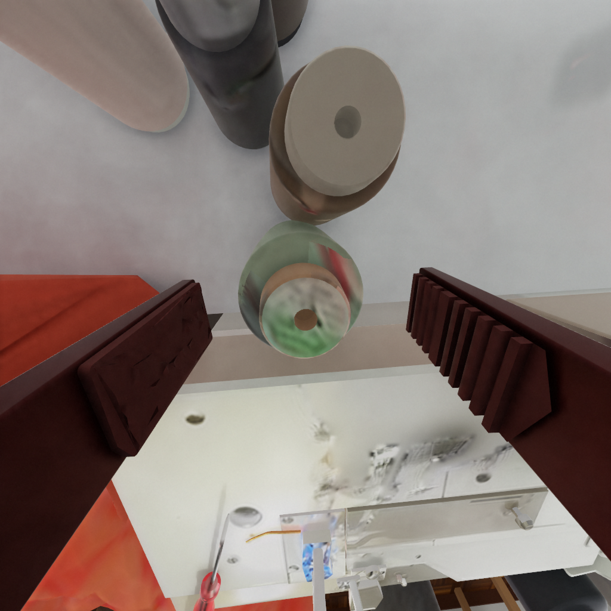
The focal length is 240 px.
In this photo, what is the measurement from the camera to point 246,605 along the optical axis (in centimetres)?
22.8

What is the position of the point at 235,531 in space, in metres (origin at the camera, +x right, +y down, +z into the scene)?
(-0.039, 0.127, 0.134)

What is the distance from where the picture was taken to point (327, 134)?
2.50 inches

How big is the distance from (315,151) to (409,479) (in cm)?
15.9

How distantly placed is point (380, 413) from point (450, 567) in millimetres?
152

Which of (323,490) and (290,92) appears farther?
(323,490)

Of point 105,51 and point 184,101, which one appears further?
point 184,101

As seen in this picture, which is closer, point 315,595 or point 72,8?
point 72,8

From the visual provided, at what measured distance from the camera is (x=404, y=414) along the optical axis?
11.3 cm

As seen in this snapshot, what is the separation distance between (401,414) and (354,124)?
0.383 ft

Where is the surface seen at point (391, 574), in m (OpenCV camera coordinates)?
(0.059, 0.184, 0.164)

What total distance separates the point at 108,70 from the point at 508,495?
0.287 metres

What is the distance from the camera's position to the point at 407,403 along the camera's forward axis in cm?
11.1

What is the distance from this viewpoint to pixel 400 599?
0.520 metres

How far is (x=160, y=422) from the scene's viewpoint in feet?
0.348

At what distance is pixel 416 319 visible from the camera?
0.242 ft

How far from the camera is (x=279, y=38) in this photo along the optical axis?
13.5 centimetres
